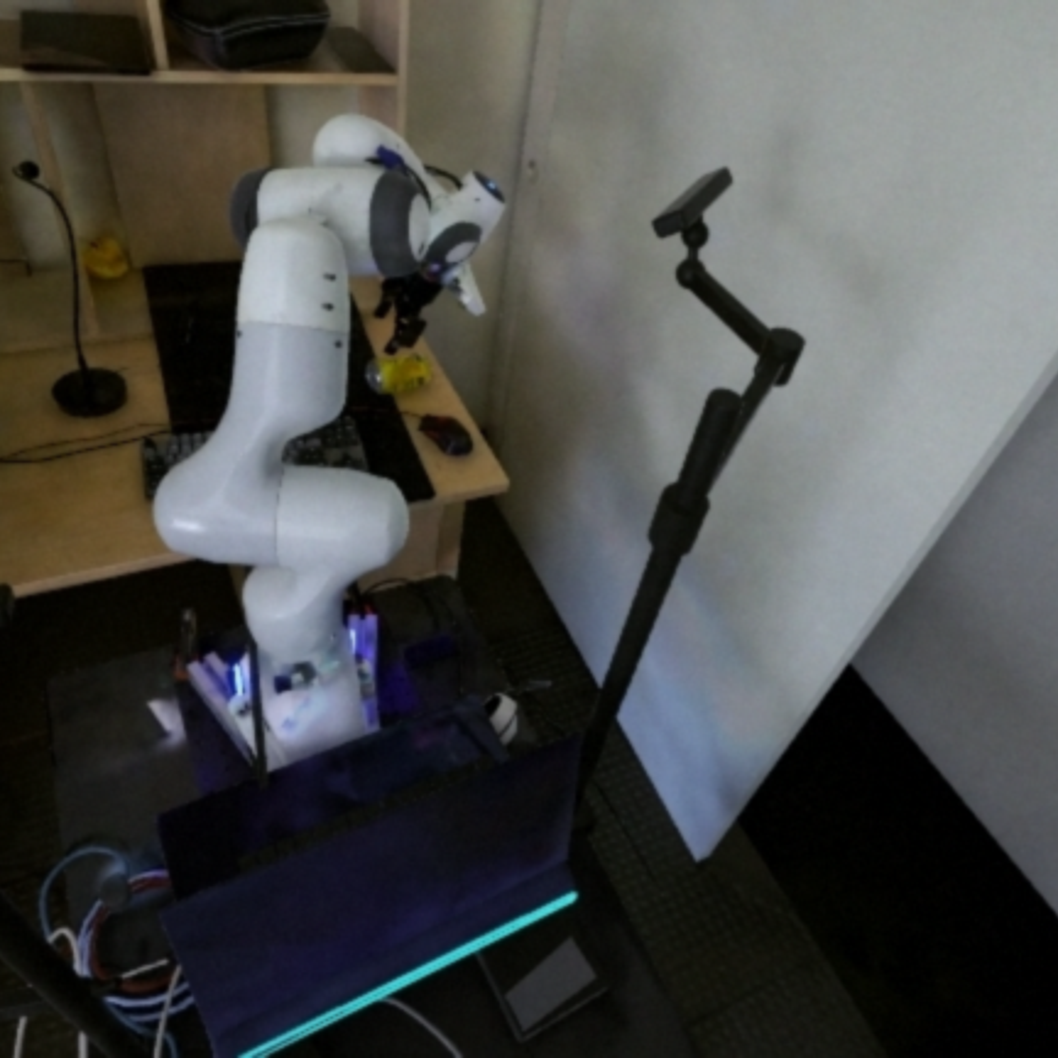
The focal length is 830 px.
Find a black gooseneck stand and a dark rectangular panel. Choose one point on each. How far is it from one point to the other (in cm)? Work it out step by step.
Black gooseneck stand: pixel (94, 400), depth ≈ 146.7 cm
Dark rectangular panel: pixel (255, 939), depth ≈ 73.3 cm
Gap across the image ≈ 80.7 cm
Depth gap = 146.7 − 73.3 = 73.4 cm
Total distance = √(gap across the image² + depth gap²) = √(80.7² + 73.4²) = 109.1 cm
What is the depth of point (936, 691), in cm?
199.8
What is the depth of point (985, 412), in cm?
99.0
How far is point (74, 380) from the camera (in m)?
1.493
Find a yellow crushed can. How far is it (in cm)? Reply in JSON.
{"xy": [385, 383], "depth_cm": 159.8}
